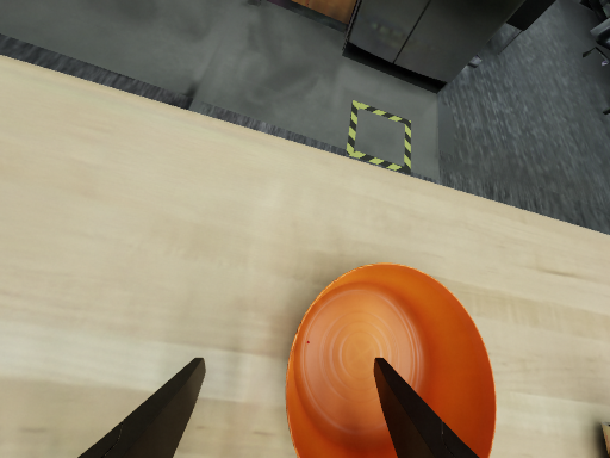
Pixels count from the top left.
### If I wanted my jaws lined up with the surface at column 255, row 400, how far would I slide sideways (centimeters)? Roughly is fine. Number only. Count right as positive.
-2

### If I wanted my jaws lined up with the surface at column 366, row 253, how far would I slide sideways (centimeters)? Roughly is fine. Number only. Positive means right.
+6

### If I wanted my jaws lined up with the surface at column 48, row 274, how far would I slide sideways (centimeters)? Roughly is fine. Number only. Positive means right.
-15

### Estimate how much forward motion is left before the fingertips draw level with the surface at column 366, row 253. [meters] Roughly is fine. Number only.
0.08

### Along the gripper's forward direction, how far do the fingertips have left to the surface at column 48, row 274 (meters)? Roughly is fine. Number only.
0.03

